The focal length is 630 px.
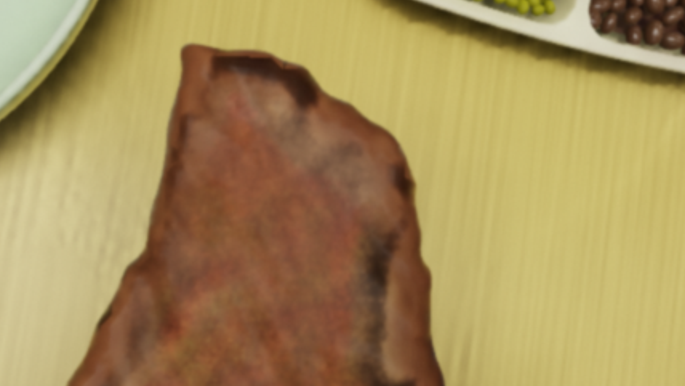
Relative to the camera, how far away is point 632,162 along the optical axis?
0.226 meters

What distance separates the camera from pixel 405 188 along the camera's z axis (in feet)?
0.331

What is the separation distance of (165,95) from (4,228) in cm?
6.5

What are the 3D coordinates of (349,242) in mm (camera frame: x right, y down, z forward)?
(1, 8, 100)

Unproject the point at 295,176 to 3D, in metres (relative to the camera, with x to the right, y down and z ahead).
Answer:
(-0.008, -0.002, 0.098)

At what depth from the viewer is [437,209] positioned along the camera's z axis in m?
0.211

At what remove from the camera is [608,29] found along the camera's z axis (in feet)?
0.707

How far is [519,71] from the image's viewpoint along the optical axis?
22.2 centimetres

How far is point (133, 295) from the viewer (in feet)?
0.307

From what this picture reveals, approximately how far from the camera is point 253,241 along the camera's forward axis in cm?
9.7

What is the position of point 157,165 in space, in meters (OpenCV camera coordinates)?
(-0.059, -0.008, 0.194)

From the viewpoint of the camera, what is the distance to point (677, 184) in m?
0.228

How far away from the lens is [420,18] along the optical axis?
0.714 feet
